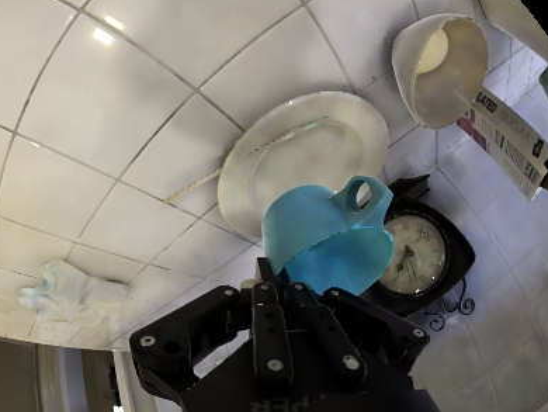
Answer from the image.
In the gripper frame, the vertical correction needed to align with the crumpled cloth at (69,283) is 8.7 centimeters down.
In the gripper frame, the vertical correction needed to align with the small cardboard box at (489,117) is 15.8 centimeters up.
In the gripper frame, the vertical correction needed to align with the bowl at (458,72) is 19.4 centimeters up.
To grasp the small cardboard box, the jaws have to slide right.
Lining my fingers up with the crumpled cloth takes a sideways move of 26.3 centimeters left.
